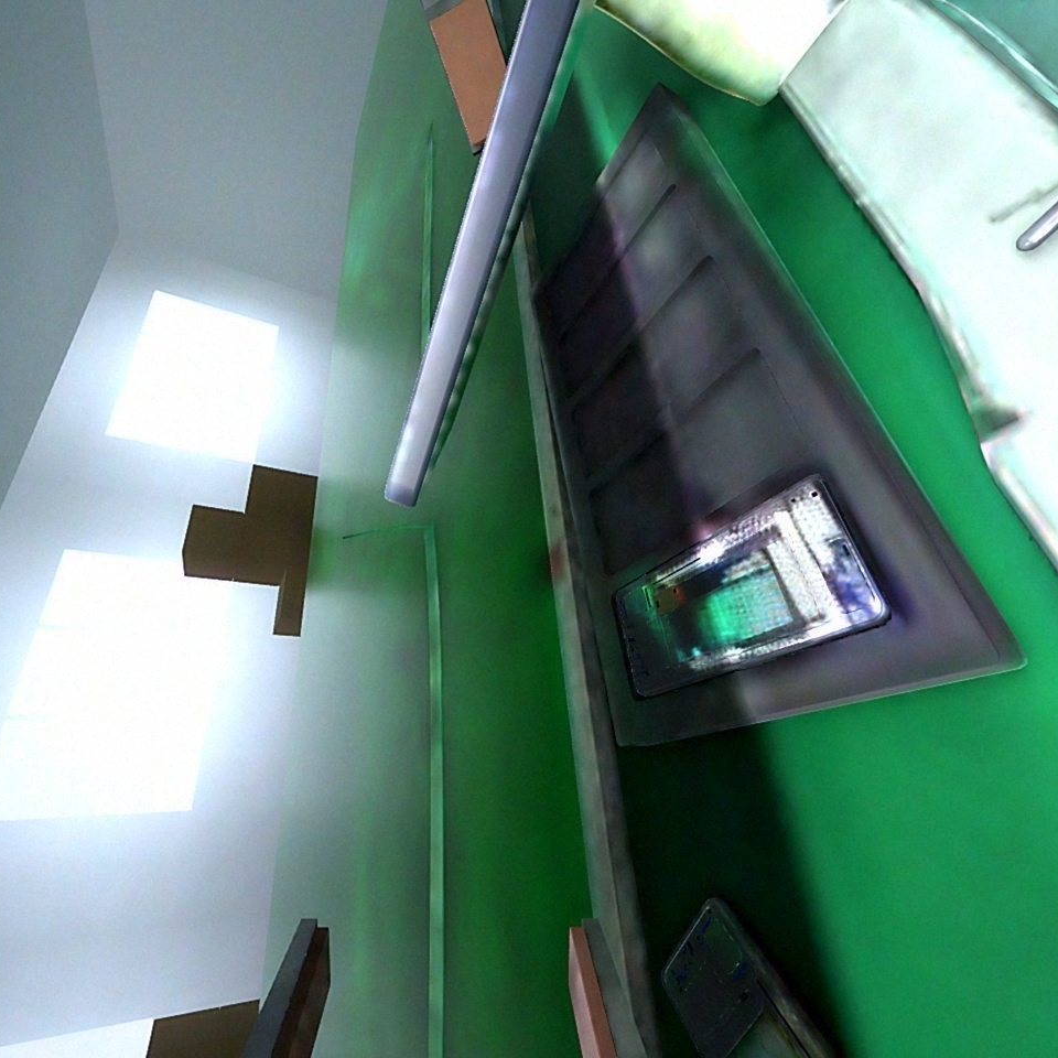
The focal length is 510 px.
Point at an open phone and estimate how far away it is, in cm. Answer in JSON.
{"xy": [756, 595], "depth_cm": 28.6}
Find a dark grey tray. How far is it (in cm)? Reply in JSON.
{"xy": [640, 333], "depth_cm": 42.1}
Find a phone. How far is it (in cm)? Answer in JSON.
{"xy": [721, 1000], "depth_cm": 28.7}
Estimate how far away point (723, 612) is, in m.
0.303
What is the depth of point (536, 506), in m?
0.552
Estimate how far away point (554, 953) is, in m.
0.412
